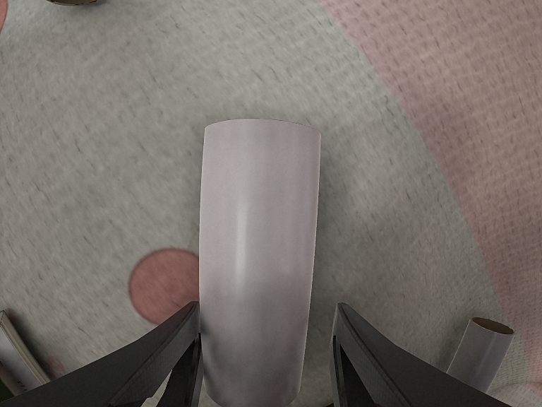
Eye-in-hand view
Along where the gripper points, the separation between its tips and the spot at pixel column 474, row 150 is 0.063 metres.
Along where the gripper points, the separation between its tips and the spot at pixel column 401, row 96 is 0.071 metres.
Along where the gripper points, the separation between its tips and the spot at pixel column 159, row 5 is 0.047 metres.
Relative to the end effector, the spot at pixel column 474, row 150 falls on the right.
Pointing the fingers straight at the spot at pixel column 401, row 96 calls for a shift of 0.073 metres right and 0.081 metres up.
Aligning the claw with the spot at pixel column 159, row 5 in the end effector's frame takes 0.049 metres left and 0.123 metres up.
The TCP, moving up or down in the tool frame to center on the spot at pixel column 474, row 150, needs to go 0.056 metres up.
